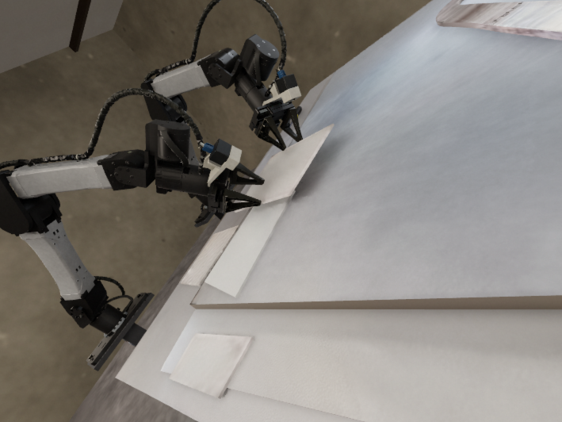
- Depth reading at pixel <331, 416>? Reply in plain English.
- The picture puts pixel <331, 416> at a depth of 223 mm.
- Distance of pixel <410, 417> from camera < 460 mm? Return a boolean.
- True
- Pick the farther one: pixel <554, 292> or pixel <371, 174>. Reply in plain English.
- Of pixel <554, 292> and pixel <371, 174>, the more distant from the viewpoint is pixel <371, 174>.
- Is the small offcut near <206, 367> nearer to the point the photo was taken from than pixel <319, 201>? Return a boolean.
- True
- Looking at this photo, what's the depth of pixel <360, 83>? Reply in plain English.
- Pixel <360, 83> sits 832 mm from the camera.
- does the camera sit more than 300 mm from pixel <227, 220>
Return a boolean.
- True
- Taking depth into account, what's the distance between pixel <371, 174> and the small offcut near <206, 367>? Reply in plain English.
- Going straight from pixel <371, 174> to the small offcut near <206, 367> covers 367 mm.
